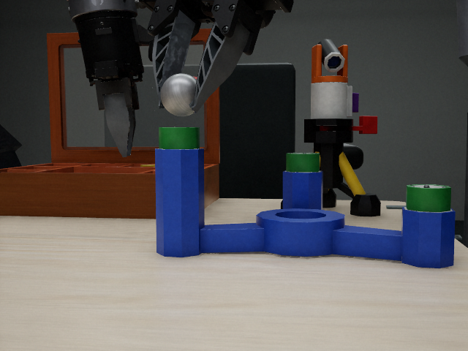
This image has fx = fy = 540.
For the green socket at column 186, row 138, the width is 17 mm.
Looking through the camera, the green socket at column 186, row 138 is about 421 mm away.
In camera coordinates, the forked cylinder at column 333, row 99 has a depth of 632 mm.
The width of the silver ball at column 179, row 94 is 27 mm.
Relative to the camera, the stand at column 317, row 131 sits at a depth of 633 mm.
